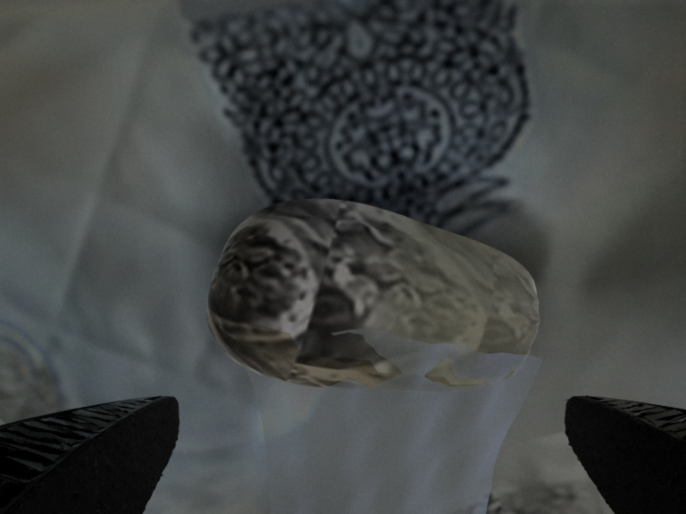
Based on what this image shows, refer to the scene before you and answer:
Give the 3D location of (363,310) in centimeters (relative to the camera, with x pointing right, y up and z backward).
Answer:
(0.5, -1.2, -12.7)

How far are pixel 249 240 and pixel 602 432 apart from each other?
89 millimetres

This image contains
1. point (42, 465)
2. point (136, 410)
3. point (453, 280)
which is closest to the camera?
point (42, 465)

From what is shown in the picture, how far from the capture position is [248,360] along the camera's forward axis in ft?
0.442

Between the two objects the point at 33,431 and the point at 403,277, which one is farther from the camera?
the point at 403,277

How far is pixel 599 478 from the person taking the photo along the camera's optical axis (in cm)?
11.9

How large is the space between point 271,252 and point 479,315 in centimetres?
5.1

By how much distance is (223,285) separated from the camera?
0.131 meters

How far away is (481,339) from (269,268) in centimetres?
5.3

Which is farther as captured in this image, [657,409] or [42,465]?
[657,409]

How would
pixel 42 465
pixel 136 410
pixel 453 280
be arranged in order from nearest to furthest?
pixel 42 465, pixel 136 410, pixel 453 280

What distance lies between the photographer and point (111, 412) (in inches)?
4.39

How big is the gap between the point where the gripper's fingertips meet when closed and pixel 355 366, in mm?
28

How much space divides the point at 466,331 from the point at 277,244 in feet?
0.161

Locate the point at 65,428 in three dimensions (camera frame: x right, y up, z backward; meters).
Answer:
(-0.050, -0.031, -0.100)

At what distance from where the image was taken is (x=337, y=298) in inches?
4.98

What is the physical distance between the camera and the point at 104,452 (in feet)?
0.318

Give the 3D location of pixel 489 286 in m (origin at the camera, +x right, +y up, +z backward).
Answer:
(0.035, -0.007, -0.135)

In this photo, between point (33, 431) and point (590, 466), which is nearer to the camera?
point (33, 431)

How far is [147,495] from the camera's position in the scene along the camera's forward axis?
11.6 cm

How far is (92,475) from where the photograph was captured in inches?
3.66

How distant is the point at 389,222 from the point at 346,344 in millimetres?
33

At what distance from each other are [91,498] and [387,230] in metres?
0.083

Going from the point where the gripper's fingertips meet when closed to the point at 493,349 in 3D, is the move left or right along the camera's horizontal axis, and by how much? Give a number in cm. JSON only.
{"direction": "right", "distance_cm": 2.9}

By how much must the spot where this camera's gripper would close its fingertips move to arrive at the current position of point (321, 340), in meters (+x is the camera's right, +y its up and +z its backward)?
(-0.012, 0.017, 0.029)

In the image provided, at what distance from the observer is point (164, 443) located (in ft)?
0.412
